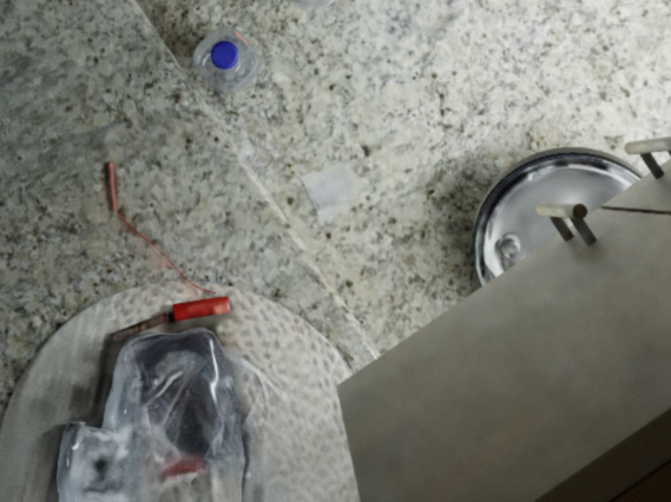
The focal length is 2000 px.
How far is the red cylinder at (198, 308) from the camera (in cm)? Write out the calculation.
Physical size: about 6.3 cm
Endpoints: (173, 312), (229, 304)
Size in the image = sqrt((229 - 173)^2 + (312 - 304)^2) = 57 px
Distance = focal length * physical size / size in the image = 2000 * 6.3 / 57 = 221.1 cm
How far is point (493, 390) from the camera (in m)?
1.178
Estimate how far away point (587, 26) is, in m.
2.342
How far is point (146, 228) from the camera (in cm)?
221.0
